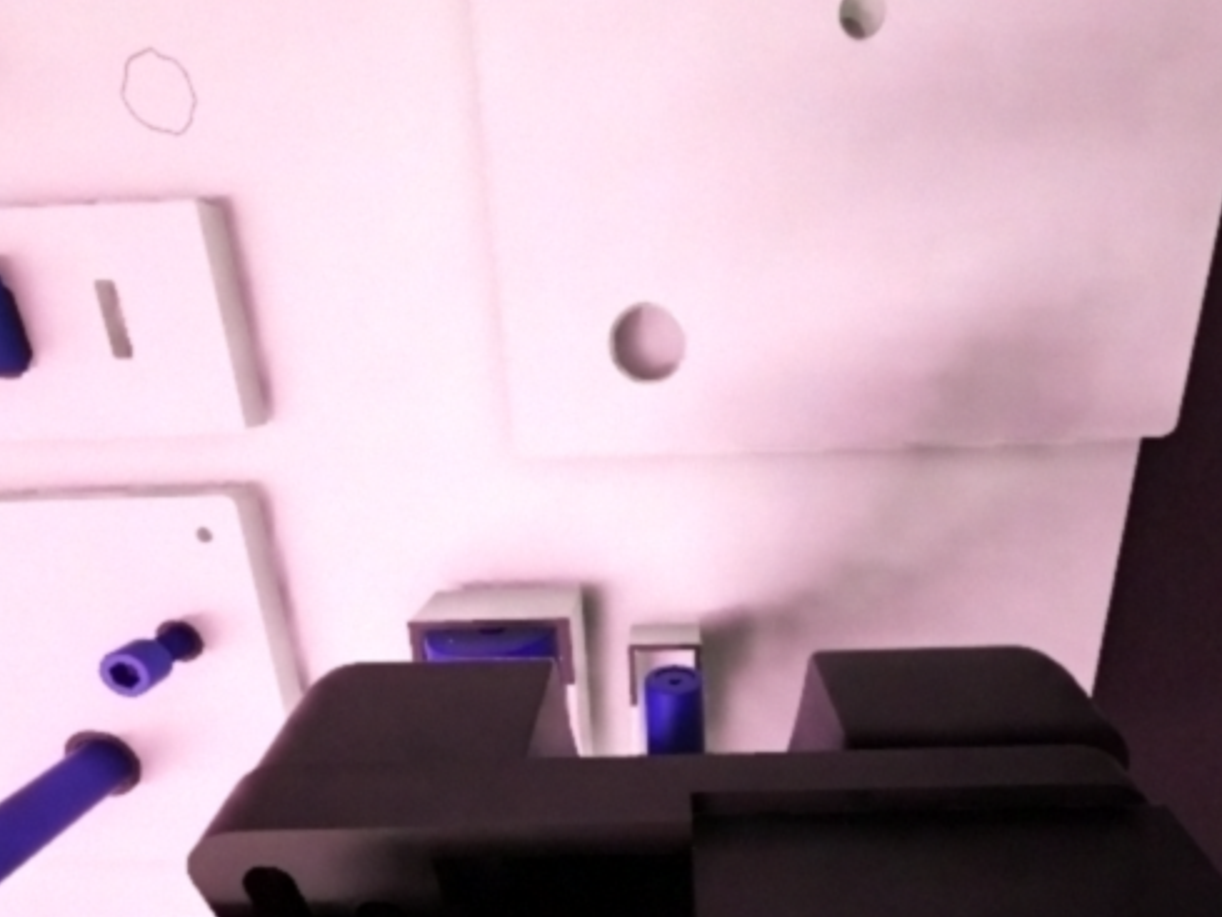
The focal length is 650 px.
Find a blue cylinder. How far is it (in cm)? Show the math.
Location: (58, 795)
Edge pixels: (7, 795), (44, 848)
Size in pixels = sqrt((44 - 7)**2 + (848 - 795)**2) = 65 px
Actual size ~ 1.6 cm
Distance = focal length * actual size / size in pixels = 650 * 1.6 / 65 = 16.0 cm
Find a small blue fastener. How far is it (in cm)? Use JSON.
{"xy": [146, 668], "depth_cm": 15.5}
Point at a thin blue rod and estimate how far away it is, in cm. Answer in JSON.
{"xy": [665, 718], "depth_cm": 14.4}
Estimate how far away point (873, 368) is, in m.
0.143
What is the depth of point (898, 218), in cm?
13.4
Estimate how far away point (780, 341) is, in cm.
14.2
